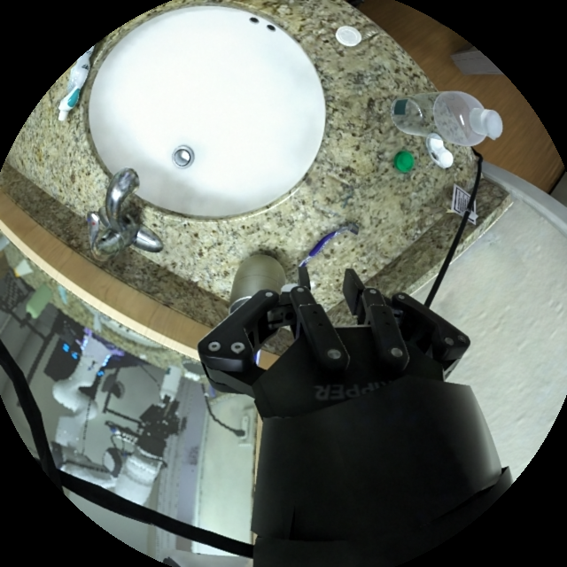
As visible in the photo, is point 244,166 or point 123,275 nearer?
point 123,275

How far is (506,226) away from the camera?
18.4cm

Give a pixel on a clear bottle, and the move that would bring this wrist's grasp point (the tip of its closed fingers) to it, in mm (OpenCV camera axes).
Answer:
(437, 113), offset (108, -151, -59)

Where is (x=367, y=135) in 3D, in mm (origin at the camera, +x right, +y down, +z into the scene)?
(113, -199, 219)

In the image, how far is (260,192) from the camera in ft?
1.189

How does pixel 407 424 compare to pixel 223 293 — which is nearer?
pixel 407 424

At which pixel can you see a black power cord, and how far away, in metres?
(463, 200), 0.225 metres

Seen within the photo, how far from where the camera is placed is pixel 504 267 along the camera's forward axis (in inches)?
6.97

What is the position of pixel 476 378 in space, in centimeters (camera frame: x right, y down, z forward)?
(23.8, 11.8, 16.2)

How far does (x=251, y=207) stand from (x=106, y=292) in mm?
290

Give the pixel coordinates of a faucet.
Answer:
[112,245]

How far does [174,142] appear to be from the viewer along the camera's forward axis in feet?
1.100

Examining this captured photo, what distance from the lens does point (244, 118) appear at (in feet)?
0.997

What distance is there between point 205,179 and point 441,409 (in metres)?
0.484

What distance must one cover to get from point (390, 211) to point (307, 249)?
153 millimetres

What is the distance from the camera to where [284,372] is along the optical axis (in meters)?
0.072

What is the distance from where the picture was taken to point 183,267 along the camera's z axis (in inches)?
14.63

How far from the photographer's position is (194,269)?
0.375 metres

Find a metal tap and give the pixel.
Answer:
(128, 229)

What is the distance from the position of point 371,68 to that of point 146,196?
422 millimetres

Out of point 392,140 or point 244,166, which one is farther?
point 244,166
